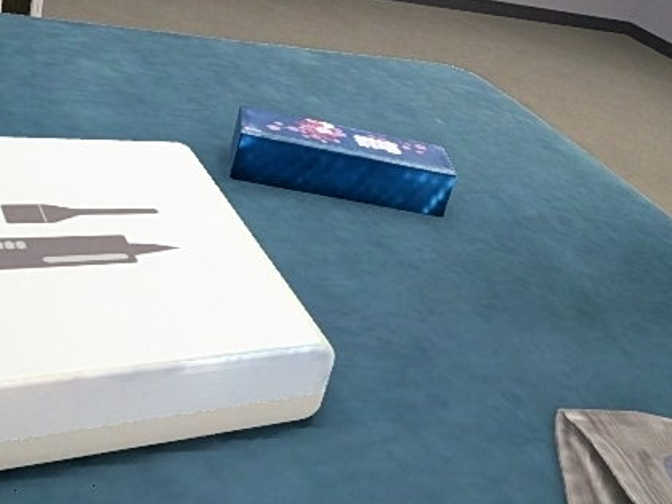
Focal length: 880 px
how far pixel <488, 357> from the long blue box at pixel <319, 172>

Roughly 7.5 inches

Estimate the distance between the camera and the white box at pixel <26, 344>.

Roughly 13.8 inches

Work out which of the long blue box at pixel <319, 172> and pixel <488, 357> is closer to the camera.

Pixel <488, 357>

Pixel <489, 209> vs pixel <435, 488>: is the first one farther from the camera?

Yes

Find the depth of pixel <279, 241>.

Roughly 22.2 inches

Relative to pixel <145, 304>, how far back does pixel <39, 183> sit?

Roughly 2.5 inches

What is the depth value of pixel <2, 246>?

Roughly 15.8 inches

